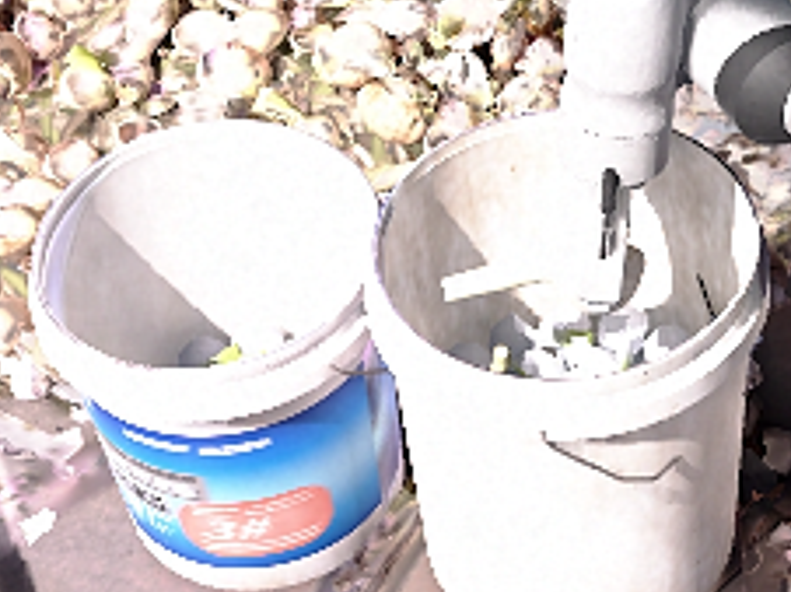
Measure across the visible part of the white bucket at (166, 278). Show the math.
True span ≈ 39.4 cm
Edge pixels: (193, 122), (234, 588)
Span in pixels = √((234 − 193)² + (588 − 122)²) = 468 px
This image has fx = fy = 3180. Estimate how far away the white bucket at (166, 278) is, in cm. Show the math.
Depth = focal length × true span / span in pixels = 3180 × 39.4 / 468 = 267.7 cm
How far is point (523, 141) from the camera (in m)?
2.616
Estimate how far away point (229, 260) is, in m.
2.767
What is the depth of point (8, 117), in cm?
303.9
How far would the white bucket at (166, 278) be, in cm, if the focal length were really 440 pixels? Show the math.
Depth = focal length × true span / span in pixels = 440 × 39.4 / 468 = 37.0 cm
